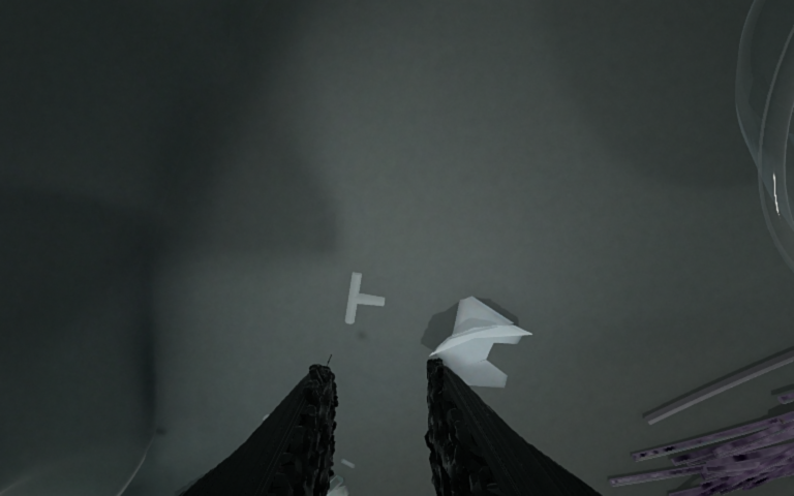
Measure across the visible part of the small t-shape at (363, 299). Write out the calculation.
Physical size: about 1.2 cm
Endpoints: (348, 297), (384, 303)
Apparent size = sqrt((384 - 348)^2 + (303 - 297)^2) = 36 px
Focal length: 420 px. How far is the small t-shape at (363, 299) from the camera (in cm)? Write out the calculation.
Distance = focal length * physical size / apparent size = 420 * 1.2 / 36 = 14.0 cm
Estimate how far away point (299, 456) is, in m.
0.06
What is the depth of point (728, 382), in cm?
16.4
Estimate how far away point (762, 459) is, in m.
0.18
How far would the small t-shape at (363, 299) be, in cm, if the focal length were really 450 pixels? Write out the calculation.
Distance = focal length * physical size / apparent size = 450 * 1.2 / 36 = 15.0 cm
